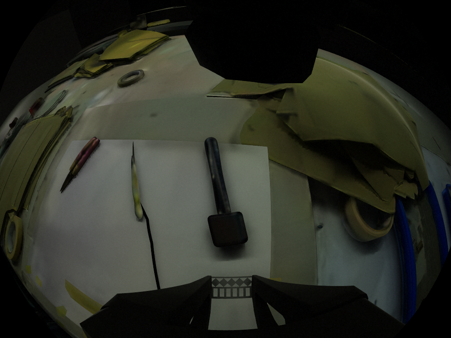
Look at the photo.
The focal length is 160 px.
[request] Robot, how far forward along the gripper's pointing direction is the tape roll at pixel (347, 211) from your fingertips? Report lengths in inches. A rough figure will do.
[reply] 3 inches
[request] Should the gripper go up or down in the onboard camera view so it's aimed squarely at the grey work board at pixel (209, 112)?
[reply] up
[request] What is the projected distance from the fingertips to the grey work board at pixel (209, 112) along the approach direction? Report lengths in inches. A rough figure will do.
[reply] 5 inches
[request] How far sideways must you move the gripper to be aligned with the grey work board at pixel (209, 112)? Report lengths in inches. A rough figure will do.
[reply] left: 1 inch
[request] Determine the left-right offset of the tape roll at pixel (347, 211) from the fingertips. Report lengths in inches. A rough figure will do.
[reply] right: 6 inches
[request] How far is the small dark hammer at pixel (223, 231) from my fingertips? Report lengths in inches. A rough figure will do.
[reply] 2 inches
[request] camera view, up or down, to get the fingers pointed at the tape roll at pixel (347, 211)
[reply] up
